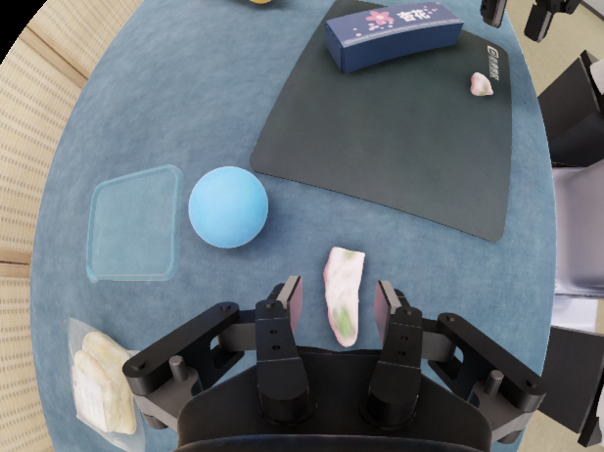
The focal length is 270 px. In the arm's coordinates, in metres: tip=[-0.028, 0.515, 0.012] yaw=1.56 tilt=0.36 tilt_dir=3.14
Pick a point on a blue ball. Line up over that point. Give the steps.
Blue ball: at (223, 217)
Spot straight below the gripper: (338, 292)
Gap right in the image ≈ -0.080 m
Gap up in the image ≈ 0.046 m
Image right, in the arm's axes = (cos(yaw), sin(yaw)) = (cos(1.56), sin(1.56)) = (0.011, 1.000)
Image up, in the arm's axes = (-sin(yaw), cos(yaw)) = (-1.000, 0.011)
Move = gap right · image right + gap up · image up = -0.080 · (0.011, 1.000) + 0.046 · (-1.000, 0.011) = (-0.047, -0.079) m
Target = tip + move = (-0.028, 0.515) + (-0.047, -0.079) = (-0.075, 0.436) m
Distance to move = √((-0.047)² + (-0.079)²) = 0.092 m
Already lined up (within 0.02 m)? 0.092 ≥ 0.02, so no
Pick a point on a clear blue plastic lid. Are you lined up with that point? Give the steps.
Clear blue plastic lid: at (136, 217)
Spot straight below the gripper: (338, 292)
Gap right in the image ≈ -0.209 m
Gap up in the image ≈ 0.059 m
Image right, in the arm's axes = (cos(yaw), sin(yaw)) = (cos(1.56), sin(1.56)) = (0.011, 1.000)
Image up, in the arm's axes = (-sin(yaw), cos(yaw)) = (-1.000, 0.011)
Move = gap right · image right + gap up · image up = -0.209 · (0.011, 1.000) + 0.059 · (-1.000, 0.011) = (-0.061, -0.208) m
Target = tip + move = (-0.028, 0.515) + (-0.061, -0.208) = (-0.089, 0.307) m
Distance to move = √((-0.061)² + (-0.208)²) = 0.217 m
Lined up (within 0.02 m)? 0.217 ≥ 0.02, so no
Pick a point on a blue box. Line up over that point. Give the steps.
Blue box: at (412, 29)
Spot straight below the gripper: (338, 292)
Gap right in the image ≈ 0.062 m
Gap up in the image ≈ 0.265 m
Image right, in the arm's axes = (cos(yaw), sin(yaw)) = (cos(1.56), sin(1.56)) = (0.011, 1.000)
Image up, in the arm's axes = (-sin(yaw), cos(yaw)) = (-1.000, 0.011)
Move = gap right · image right + gap up · image up = 0.062 · (0.011, 1.000) + 0.265 · (-1.000, 0.011) = (-0.264, 0.065) m
Target = tip + move = (-0.028, 0.515) + (-0.264, 0.065) = (-0.292, 0.580) m
Distance to move = √((-0.264)² + 0.065²) = 0.272 m
Already lined up (within 0.02 m)? 0.272 ≥ 0.02, so no
